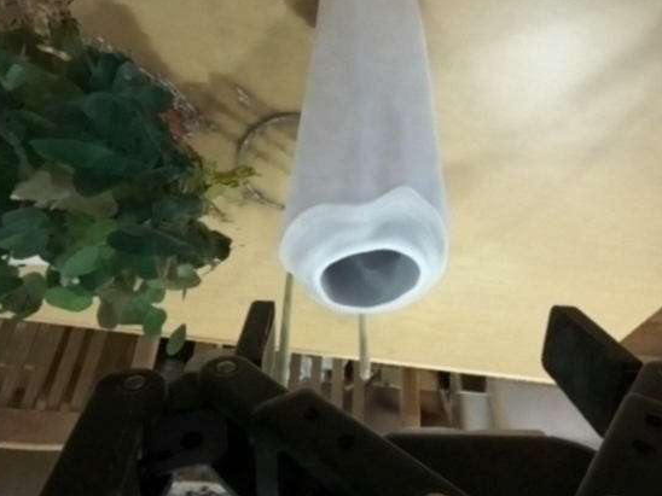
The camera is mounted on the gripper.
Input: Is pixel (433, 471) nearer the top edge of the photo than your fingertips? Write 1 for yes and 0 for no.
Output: 0
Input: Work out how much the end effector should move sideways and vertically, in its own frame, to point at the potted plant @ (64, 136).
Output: left 15.6 centimetres and up 4.8 centimetres
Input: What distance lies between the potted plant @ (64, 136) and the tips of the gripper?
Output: 19.4 centimetres
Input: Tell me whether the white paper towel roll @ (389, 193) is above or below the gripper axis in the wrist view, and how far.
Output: up 3.2 centimetres
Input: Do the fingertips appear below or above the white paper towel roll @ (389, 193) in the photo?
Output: below
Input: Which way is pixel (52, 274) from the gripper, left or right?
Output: left
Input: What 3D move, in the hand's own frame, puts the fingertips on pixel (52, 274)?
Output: left 28.1 centimetres, down 9.9 centimetres and forward 29.1 centimetres
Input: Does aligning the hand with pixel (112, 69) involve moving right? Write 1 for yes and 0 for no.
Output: 0
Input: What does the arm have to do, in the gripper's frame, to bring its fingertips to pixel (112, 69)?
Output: left 13.5 centimetres, up 8.0 centimetres and forward 12.5 centimetres
